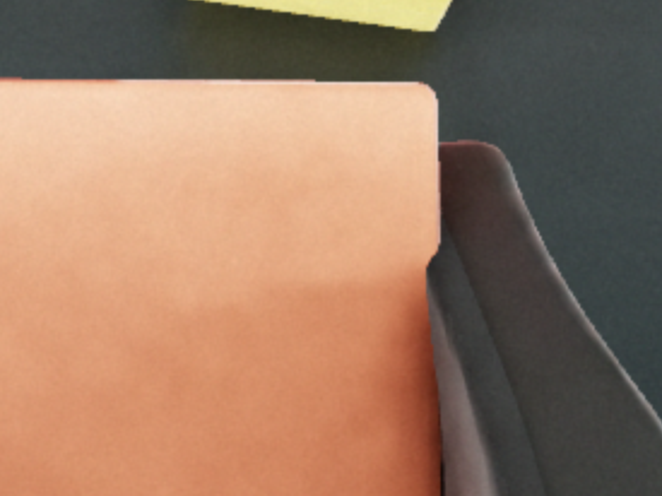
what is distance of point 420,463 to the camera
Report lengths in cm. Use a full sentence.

Looking through the camera, point 420,463 is about 9.0 cm away.

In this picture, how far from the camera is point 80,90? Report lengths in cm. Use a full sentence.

The distance between the lens and point 80,90 is 9.1 cm.

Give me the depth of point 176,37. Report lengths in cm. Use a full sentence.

The distance between the camera and point 176,37 comes out to 24.1 cm.

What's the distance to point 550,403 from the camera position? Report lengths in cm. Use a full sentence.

Point 550,403 appears at a camera distance of 8.3 cm.

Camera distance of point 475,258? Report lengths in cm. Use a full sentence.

By my estimate, point 475,258 is 9.1 cm from the camera.

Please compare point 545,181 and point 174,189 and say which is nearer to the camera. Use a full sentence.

Out of point 545,181 and point 174,189, closest to the camera is point 174,189.

